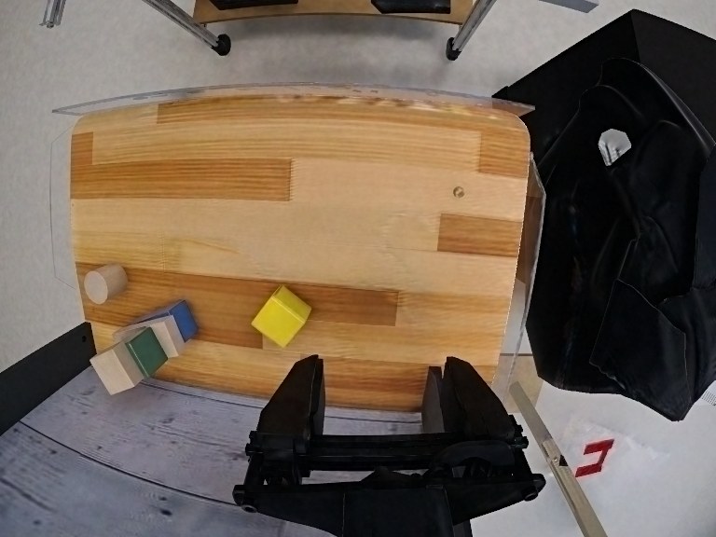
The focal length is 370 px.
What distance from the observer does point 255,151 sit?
25.3 centimetres

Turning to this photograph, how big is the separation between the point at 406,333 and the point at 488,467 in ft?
0.573

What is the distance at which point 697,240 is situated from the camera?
0.226m

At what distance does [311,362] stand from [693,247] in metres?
0.368

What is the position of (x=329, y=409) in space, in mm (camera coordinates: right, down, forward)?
(-24, 121, 297)

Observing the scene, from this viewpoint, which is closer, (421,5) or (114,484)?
(114,484)

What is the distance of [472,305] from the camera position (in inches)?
10.75

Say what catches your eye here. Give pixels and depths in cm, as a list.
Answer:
- green cube (148, 342): 23.3 cm
- natural wooden plank (167, 328): 24.4 cm
- natural wooden block (121, 373): 20.4 cm
- yellow cube (282, 325): 25.3 cm
- wooden cylinder (96, 282): 25.3 cm

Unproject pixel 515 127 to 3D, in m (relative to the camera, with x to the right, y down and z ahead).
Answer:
(0.116, -0.104, 0.239)

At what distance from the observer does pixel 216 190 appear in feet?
0.858

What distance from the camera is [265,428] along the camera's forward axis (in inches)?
4.32

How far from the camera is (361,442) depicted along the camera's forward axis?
0.117 meters

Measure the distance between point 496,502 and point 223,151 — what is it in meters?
0.271

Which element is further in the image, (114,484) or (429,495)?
(114,484)

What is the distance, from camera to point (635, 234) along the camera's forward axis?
0.901 feet

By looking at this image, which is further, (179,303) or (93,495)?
(179,303)

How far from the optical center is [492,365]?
28.5 cm

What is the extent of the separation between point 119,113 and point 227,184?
0.127m
